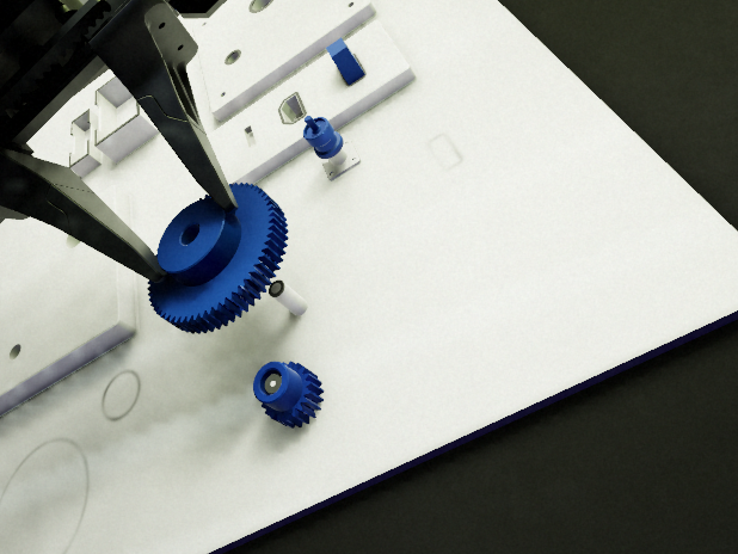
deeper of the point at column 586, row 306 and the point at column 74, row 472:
point at column 74, row 472
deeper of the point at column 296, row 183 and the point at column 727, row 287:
point at column 296, row 183
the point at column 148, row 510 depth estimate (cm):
24
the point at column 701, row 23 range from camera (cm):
24
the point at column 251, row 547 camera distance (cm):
23
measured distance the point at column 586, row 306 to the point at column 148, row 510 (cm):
18
